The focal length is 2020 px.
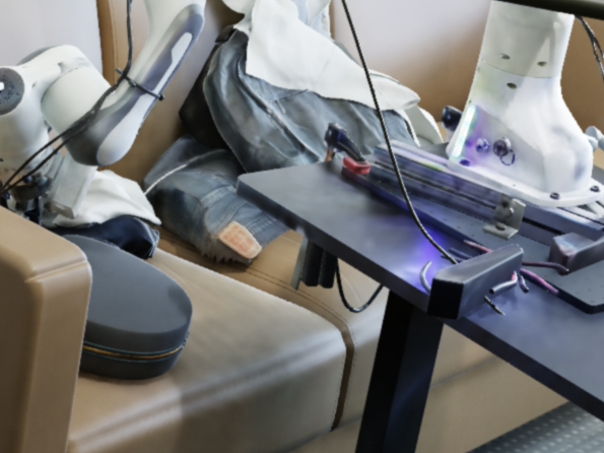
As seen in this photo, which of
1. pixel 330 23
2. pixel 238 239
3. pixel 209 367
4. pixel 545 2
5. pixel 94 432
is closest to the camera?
pixel 545 2

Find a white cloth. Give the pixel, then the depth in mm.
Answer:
(304, 52), 3344 mm

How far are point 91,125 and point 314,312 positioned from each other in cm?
57.3

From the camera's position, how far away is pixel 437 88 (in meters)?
3.956

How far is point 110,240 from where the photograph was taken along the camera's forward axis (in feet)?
9.533

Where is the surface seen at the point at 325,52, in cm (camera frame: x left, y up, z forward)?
(-3.9, 29.1, 337.1)

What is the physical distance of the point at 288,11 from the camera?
331.7cm

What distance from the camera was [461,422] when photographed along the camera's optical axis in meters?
3.410

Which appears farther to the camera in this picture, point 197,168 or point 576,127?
point 197,168

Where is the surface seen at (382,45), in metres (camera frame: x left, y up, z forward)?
(-0.149, 0.337, 3.751)

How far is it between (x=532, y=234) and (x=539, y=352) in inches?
12.49

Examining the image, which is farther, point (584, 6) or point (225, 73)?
point (225, 73)

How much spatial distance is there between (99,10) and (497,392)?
953 millimetres

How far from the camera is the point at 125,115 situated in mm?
2629

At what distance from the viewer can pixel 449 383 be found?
332.0 centimetres

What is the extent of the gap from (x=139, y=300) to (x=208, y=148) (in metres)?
0.636

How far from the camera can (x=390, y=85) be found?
3.437 metres

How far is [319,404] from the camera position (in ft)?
9.776
